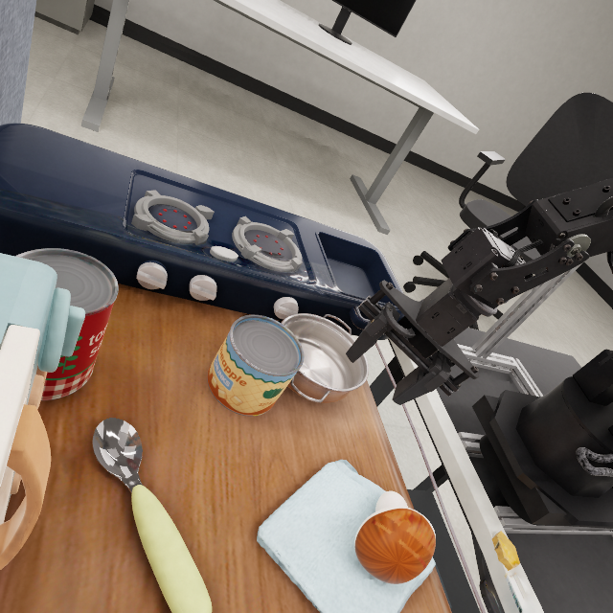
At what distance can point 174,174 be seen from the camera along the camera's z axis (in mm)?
553

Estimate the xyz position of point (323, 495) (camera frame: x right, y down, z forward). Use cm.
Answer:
(1.3, 14.7, 36.8)

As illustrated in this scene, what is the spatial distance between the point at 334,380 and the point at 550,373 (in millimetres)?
537

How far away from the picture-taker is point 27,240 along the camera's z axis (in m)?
0.401

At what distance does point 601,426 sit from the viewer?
1.512 feet

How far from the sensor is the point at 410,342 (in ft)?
1.189

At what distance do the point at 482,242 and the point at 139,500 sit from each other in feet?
0.889

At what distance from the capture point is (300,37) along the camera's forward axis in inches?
76.45

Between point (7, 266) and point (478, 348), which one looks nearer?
point (7, 266)

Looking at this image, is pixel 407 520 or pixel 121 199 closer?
pixel 407 520

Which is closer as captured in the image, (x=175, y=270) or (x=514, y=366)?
(x=175, y=270)

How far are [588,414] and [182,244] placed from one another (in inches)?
17.06

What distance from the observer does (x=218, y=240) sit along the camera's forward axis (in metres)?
0.499

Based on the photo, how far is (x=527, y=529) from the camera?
51.2cm

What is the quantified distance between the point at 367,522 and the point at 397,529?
0.88 inches

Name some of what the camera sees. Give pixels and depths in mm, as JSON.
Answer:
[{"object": "spoon", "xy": [125, 448], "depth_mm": 329}]

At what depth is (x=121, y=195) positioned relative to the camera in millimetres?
470

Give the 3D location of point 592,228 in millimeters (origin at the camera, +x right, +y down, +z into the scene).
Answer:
(171, -47, 283)
